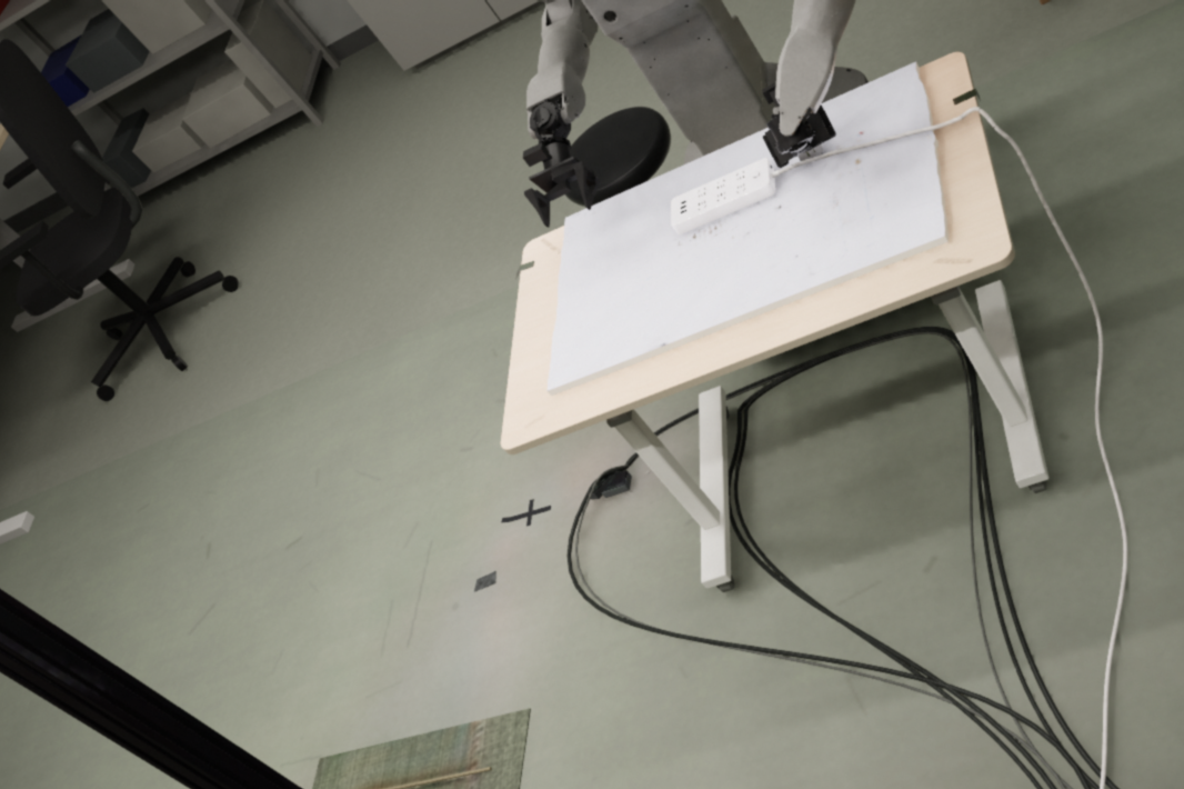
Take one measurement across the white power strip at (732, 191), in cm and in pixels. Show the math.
True size ≈ 22.7 cm
Opposite edges: (670, 218), (778, 172)
Size in pixels = √((778 - 670)² + (218 - 172)²) = 117 px
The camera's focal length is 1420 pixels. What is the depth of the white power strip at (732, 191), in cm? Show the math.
Depth = focal length × true size / size in pixels = 1420 × 22.7 / 117 = 275.5 cm
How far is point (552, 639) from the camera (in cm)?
321.7
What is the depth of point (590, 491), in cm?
340.3
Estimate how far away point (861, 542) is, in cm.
293.5
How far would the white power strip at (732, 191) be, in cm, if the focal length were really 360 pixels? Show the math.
Depth = focal length × true size / size in pixels = 360 × 22.7 / 117 = 69.8 cm
